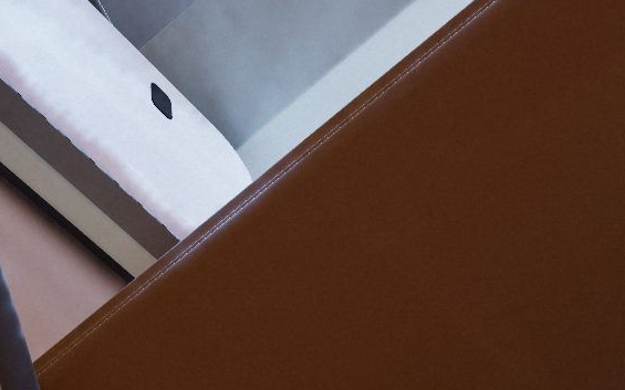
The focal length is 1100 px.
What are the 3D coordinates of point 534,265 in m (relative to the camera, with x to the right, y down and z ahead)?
(0.022, 0.007, 0.110)

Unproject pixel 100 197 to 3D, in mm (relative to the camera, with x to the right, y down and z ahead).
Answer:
(-36, 0, 187)

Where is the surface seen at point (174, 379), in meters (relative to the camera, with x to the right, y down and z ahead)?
(-0.016, 0.021, 0.126)

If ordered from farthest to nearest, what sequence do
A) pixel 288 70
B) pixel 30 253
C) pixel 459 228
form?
pixel 288 70, pixel 30 253, pixel 459 228

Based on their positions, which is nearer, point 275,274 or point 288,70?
point 275,274

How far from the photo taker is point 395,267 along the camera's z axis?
0.117 m

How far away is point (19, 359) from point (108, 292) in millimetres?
62

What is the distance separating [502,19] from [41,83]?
88mm

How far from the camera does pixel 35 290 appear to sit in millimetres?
171

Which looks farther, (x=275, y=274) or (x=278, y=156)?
(x=278, y=156)

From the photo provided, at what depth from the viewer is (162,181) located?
0.196m

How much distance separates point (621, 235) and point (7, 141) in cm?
10.9

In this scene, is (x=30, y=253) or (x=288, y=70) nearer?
(x=30, y=253)

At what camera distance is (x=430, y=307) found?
11.4 centimetres

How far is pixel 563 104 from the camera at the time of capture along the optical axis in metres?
0.113

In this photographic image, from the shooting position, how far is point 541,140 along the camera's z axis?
0.113 m

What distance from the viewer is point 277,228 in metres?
0.125

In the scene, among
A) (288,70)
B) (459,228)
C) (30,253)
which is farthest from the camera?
(288,70)

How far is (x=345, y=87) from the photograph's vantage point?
26.2 centimetres

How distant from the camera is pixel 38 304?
16.9cm

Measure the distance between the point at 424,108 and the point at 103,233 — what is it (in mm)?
86
